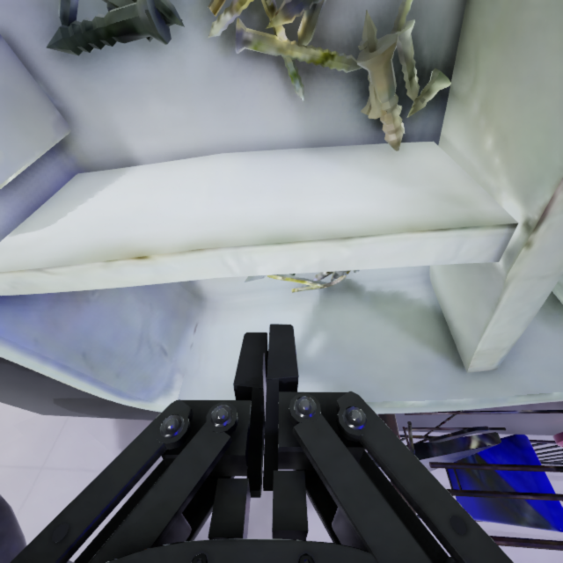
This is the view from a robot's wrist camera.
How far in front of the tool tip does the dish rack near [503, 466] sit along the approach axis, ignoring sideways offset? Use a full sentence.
Along the tool axis, the dish rack near [503, 466] sits beyond the tool tip by 0.6 centimeters.
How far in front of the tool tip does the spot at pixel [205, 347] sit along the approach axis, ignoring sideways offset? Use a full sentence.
Along the tool axis, the spot at pixel [205, 347] sits beyond the tool tip by 3.7 centimeters.
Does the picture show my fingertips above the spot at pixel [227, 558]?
Yes.
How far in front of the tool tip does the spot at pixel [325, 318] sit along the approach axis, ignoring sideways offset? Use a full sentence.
Along the tool axis, the spot at pixel [325, 318] sits beyond the tool tip by 4.5 centimeters.
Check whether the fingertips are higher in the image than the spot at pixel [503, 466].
Yes.
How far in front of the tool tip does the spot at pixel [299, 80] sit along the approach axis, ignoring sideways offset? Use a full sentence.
Along the tool axis, the spot at pixel [299, 80] sits beyond the tool tip by 2.9 centimeters.
